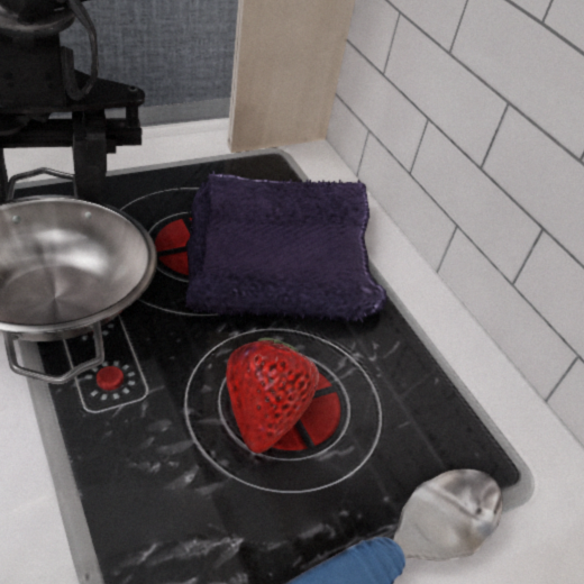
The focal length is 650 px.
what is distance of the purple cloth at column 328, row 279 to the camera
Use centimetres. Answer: Estimated at 34.3 centimetres.
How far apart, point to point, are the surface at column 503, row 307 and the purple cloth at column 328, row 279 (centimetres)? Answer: Somewhere around 9.3 centimetres.
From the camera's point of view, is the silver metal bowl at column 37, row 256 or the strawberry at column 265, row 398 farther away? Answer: I'd go with the silver metal bowl.
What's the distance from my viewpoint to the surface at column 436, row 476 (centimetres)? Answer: Depth: 27.7 centimetres.
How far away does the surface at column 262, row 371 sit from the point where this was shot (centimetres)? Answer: 26.6 centimetres.
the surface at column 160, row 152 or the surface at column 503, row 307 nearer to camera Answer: Pretty sure it's the surface at column 503, row 307.
